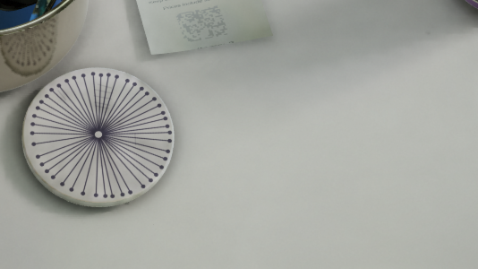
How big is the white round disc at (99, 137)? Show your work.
Physical span ≈ 10.2 cm
Endpoints: (22, 137), (173, 137)
Span in the image = 173 - 22 = 151 px
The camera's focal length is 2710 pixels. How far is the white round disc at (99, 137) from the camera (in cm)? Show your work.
Distance = focal length · physical span / span in the image = 2710 · 10.2 / 151 = 183.1 cm
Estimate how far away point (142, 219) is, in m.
1.813
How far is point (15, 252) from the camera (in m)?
1.797
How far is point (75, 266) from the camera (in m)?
1.794
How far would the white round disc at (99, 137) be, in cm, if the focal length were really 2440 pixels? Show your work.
Distance = focal length · physical span / span in the image = 2440 · 10.2 / 151 = 164.8 cm
